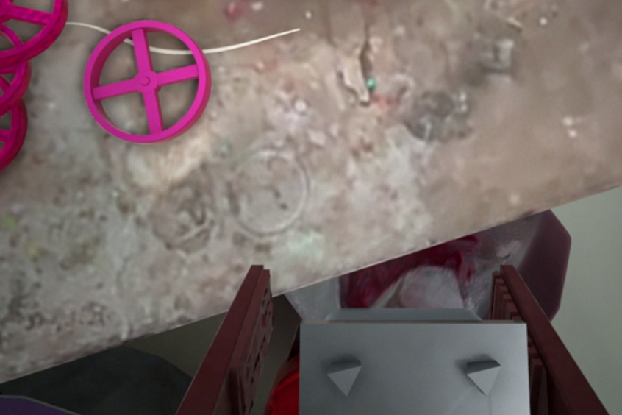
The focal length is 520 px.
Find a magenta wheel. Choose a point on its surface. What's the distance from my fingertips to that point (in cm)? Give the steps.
Where the fingertips would meet: pixel (381, 297), depth ≈ 16.1 cm
Magenta wheel: pixel (95, 63), depth ≈ 26.8 cm
Ahead = object depth − fingertip depth = 26.8 − 16.1 = 10.7 cm
Right of the fingertips ≈ -14.4 cm
Down from the fingertips ≈ -8.8 cm
Straight-line distance = √(ahead² + right² + down²) = √(10.7² + (-14.4)² + (-8.8)²) = 20.0 cm
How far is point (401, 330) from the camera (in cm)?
6.2
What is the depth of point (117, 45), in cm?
27.6
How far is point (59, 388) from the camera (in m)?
0.681
